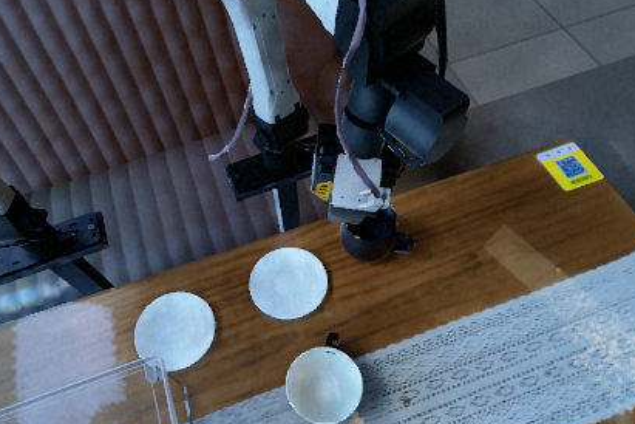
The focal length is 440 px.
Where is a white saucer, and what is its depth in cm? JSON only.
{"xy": [167, 330], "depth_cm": 71.1}
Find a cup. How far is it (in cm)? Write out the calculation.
Pixel: (309, 381)
Edges: (302, 354), (350, 415)
Apparent span = √((350 - 302)² + (415 - 354)²) = 78 px
True span ≈ 10.4 cm
Depth = focal length × true span / apparent span = 440 × 10.4 / 78 = 58.7 cm
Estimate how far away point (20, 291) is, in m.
1.167
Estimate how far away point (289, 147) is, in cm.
76.9
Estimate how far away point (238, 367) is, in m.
0.678
